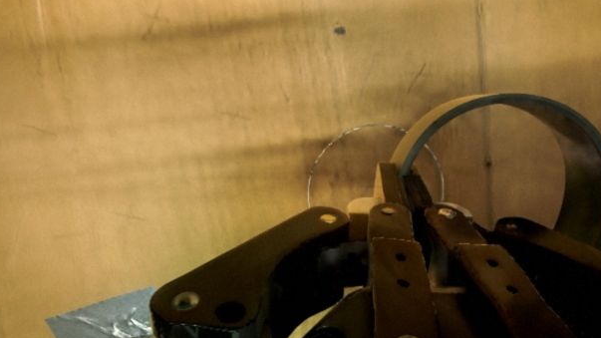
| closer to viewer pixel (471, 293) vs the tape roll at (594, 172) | pixel (471, 293) |
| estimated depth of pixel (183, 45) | 24 cm |
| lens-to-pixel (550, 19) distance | 24 cm |
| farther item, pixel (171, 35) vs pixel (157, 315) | pixel (171, 35) |
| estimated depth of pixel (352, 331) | 9 cm |
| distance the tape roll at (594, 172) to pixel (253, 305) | 14 cm |
